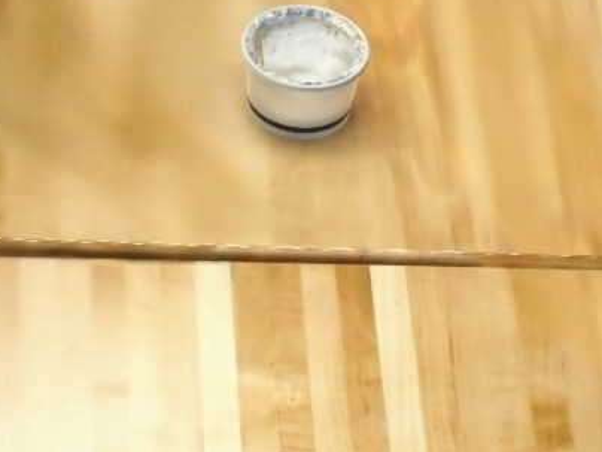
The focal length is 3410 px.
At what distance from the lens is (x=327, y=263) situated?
2553 mm

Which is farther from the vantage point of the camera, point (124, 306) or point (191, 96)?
point (191, 96)

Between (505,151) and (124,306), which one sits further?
(505,151)

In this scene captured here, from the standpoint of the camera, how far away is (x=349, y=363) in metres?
2.460

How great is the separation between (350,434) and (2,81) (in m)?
0.444

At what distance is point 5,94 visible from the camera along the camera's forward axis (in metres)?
2.639

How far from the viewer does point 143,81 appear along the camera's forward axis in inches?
104.92

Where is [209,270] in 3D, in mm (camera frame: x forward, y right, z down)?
(2517, -68, 33)

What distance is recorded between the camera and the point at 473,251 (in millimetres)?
2557

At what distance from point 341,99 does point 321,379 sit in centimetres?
26.7

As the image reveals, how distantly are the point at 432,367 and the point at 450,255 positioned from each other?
4.80 inches

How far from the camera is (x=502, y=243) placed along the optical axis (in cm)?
256.6

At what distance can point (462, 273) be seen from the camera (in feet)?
8.330

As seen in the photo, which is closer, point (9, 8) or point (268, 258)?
point (268, 258)

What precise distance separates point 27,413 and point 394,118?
431mm

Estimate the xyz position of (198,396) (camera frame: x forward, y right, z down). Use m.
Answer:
(2.423, -0.072, 0.120)

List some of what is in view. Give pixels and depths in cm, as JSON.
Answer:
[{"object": "white tub", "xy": [304, 58], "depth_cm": 267.5}]

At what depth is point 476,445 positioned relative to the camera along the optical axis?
241.2 cm
